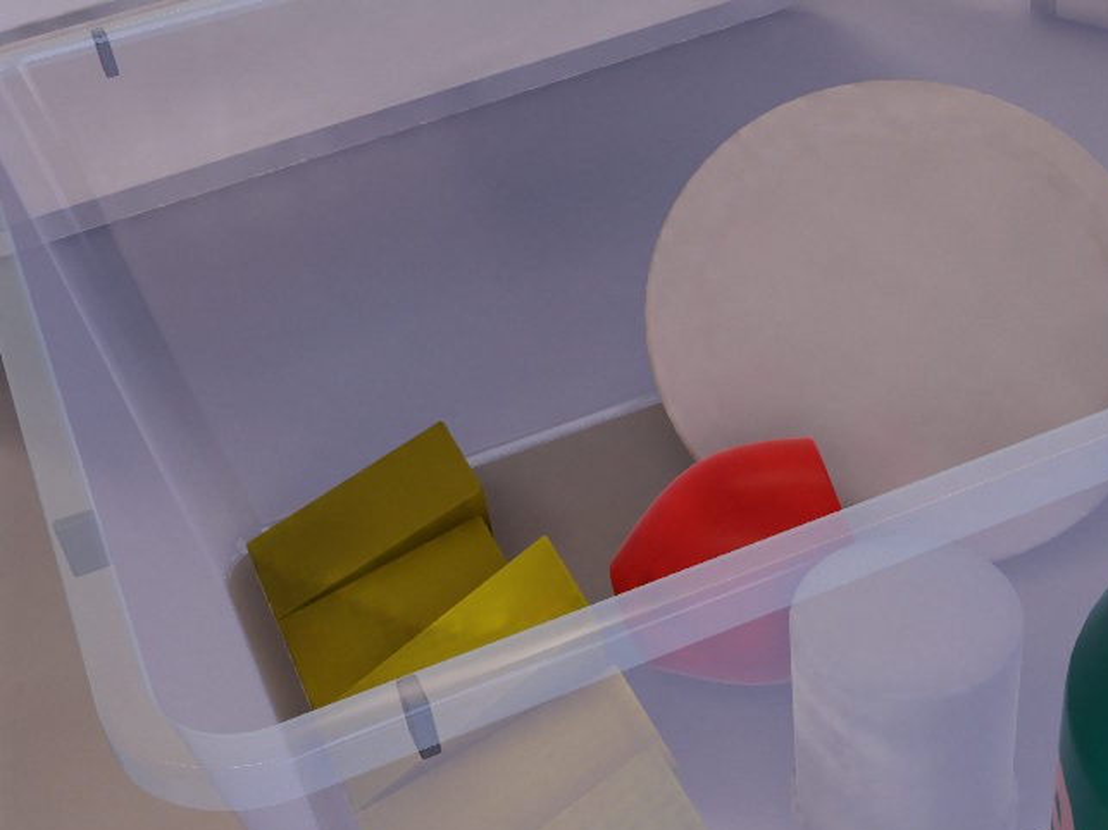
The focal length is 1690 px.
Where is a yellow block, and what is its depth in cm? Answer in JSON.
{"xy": [338, 524], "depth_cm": 35.8}
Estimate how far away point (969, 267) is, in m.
0.368
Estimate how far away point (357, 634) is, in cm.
33.7
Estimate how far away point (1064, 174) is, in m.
0.374
